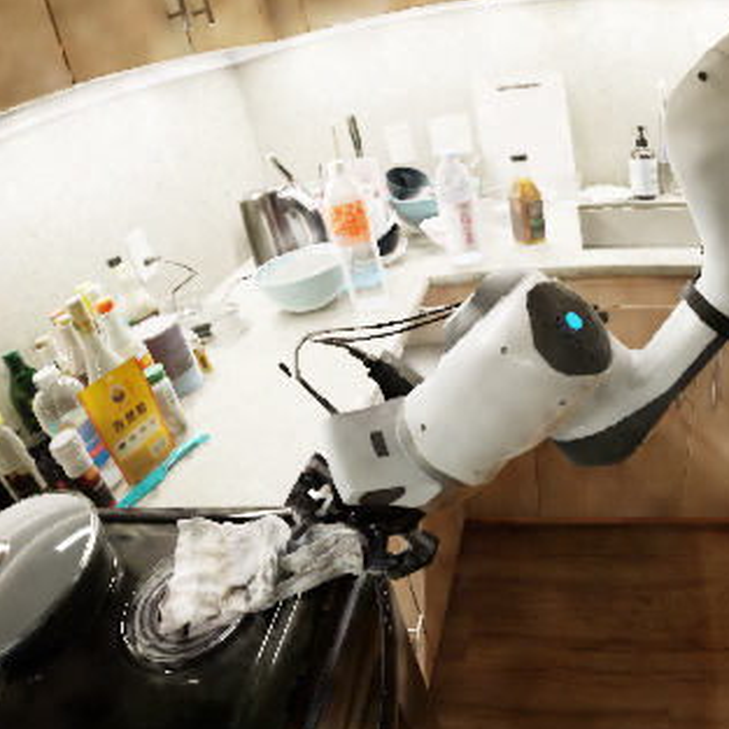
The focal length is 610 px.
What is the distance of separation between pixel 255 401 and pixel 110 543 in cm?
37.5

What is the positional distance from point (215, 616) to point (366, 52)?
1639 millimetres

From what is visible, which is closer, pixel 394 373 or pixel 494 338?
pixel 494 338

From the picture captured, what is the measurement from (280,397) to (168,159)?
0.831 metres

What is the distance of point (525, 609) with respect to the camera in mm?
1491

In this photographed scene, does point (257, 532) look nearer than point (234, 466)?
Yes

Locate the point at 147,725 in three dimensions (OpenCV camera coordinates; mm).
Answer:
(-203, 311, 458)

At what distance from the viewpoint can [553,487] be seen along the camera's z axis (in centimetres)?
157.6

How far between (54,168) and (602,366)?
114.4 centimetres

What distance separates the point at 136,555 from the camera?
0.674 metres

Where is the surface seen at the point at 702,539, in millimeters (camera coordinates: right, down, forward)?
(977, 463, 1530)

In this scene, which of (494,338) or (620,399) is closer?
(494,338)

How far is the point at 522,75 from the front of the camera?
5.267ft

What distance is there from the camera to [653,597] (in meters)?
1.407

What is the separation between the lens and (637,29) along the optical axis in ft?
4.718

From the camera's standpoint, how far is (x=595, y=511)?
157.6 cm

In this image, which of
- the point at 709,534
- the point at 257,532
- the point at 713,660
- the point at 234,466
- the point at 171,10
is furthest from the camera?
the point at 709,534

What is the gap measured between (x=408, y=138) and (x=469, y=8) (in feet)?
1.447

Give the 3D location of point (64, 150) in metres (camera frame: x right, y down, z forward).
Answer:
(-0.609, -0.470, 1.129)

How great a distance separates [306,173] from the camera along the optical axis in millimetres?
1931

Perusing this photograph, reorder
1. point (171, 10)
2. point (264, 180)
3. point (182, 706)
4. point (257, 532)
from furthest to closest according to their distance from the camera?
1. point (264, 180)
2. point (171, 10)
3. point (257, 532)
4. point (182, 706)

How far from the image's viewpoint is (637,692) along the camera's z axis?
3.876 ft

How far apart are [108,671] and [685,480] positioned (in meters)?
1.440
